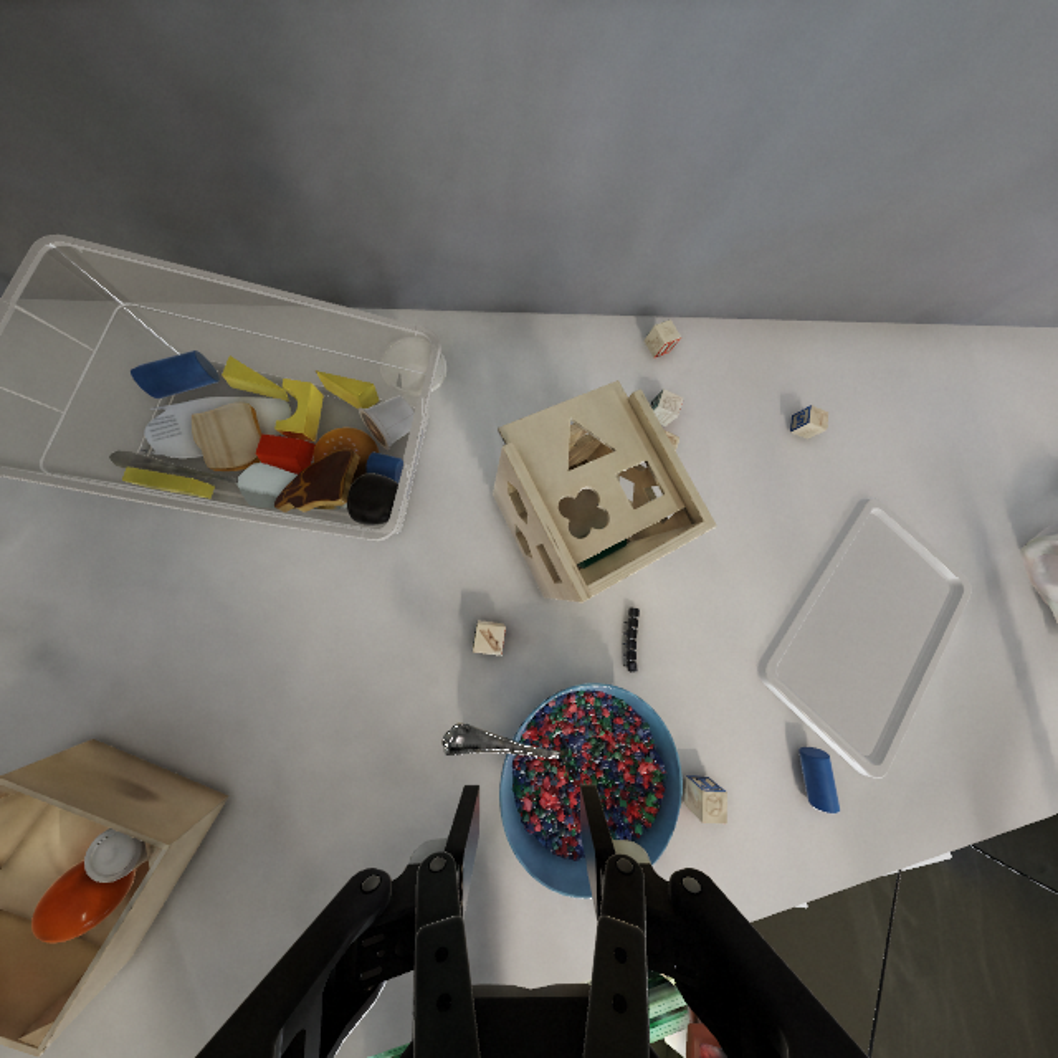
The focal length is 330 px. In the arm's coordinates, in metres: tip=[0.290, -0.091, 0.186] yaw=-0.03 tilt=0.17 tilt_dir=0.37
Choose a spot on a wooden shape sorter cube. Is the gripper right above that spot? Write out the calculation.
Wooden shape sorter cube: pixel (552, 485)
Spot straight below the gripper: (497, 676)
Error right in the picture ≈ 0.036 m
Error up in the picture ≈ 0.183 m
Picture right, in the arm's axes = (cos(yaw), sin(yaw)) = (cos(-0.03), sin(-0.03)) = (1.000, -0.030)
Picture up, in the arm's axes = (-sin(yaw), cos(yaw)) = (0.030, 1.000)
Move = error right × picture right + error up × picture up = 0.036 × (1.000, -0.030) + 0.183 × (0.030, 1.000) = (0.041, 0.182) m
Target = tip + move = (0.290, -0.091) + (0.041, 0.182) = (0.331, 0.091) m
Distance to move = √(0.041² + 0.182²) = 0.187 m
Lined up (within 0.02 m)? 0.187 ≥ 0.02, so no
